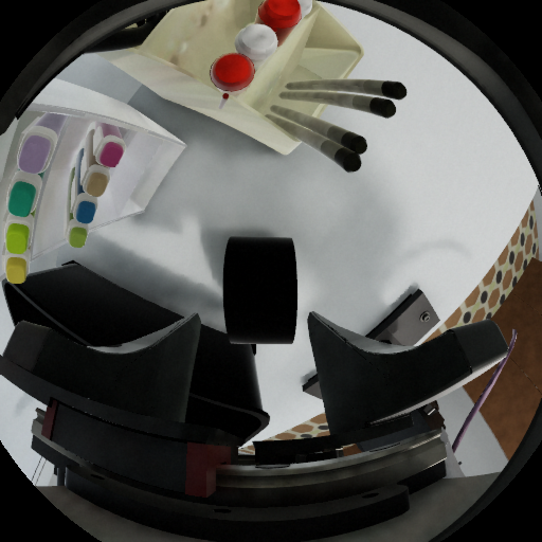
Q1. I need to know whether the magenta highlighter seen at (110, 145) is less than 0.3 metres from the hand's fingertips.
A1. yes

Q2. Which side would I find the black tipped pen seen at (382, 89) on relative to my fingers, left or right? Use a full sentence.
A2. The black tipped pen seen at (382, 89) lies to the gripper's right.

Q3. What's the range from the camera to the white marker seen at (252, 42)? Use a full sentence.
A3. The white marker seen at (252, 42) appears at a camera distance of 0.048 metres.

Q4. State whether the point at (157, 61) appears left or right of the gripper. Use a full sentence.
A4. The side of the gripper that the point at (157, 61) is on is the left.

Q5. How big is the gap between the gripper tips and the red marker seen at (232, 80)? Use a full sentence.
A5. The red marker seen at (232, 80) sits 0.124 metres from the gripper's fingertips.

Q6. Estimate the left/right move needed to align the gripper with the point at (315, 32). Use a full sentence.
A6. Measured sideways from the fingers, the position of the point at (315, 32) is 0.046 metres to the right.

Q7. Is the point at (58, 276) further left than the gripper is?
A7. yes

